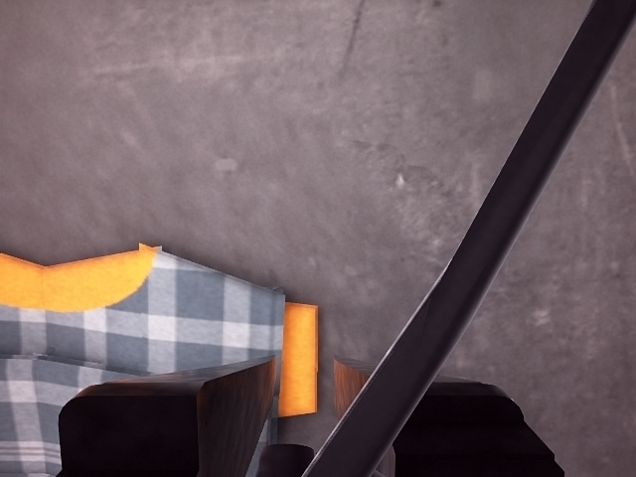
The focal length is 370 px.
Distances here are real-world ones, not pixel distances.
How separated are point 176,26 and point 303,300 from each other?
0.154 m

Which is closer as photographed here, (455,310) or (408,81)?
(455,310)

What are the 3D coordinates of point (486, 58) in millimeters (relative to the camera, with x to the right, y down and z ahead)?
(80, -86, 178)

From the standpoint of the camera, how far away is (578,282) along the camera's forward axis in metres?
0.195

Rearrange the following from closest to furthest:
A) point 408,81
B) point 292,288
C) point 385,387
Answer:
point 385,387, point 408,81, point 292,288

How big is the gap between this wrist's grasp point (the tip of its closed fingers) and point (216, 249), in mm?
82

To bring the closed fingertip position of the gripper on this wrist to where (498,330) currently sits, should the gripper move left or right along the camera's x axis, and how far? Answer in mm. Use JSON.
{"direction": "right", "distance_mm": 104}

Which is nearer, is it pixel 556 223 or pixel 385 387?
pixel 385 387

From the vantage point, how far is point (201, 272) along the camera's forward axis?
192 mm

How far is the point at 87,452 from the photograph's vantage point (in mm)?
82

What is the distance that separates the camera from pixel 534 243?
0.192 m

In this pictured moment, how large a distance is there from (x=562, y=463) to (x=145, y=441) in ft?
0.782

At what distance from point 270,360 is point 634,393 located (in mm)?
205

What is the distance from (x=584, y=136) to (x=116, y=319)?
25.9 cm

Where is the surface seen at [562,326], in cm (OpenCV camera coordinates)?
(13.1, 4.7, 20.0)

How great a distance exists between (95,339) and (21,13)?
6.79 inches

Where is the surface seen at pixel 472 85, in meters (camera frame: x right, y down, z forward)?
(0.075, -0.074, 0.180)

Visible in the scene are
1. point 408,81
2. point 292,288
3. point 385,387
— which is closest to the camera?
point 385,387

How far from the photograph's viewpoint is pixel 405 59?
0.591 feet

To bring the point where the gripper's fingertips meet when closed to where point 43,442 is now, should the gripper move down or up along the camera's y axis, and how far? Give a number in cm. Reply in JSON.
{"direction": "down", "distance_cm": 6.5}

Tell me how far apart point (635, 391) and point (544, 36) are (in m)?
0.193

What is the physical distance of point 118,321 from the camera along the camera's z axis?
0.667ft

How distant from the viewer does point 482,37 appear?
0.578ft

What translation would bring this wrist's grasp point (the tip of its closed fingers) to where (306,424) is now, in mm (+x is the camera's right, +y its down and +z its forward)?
(-1, 56, 60)

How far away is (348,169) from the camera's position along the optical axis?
19.1 centimetres

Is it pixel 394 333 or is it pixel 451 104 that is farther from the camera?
pixel 394 333

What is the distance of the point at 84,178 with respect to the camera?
201 mm
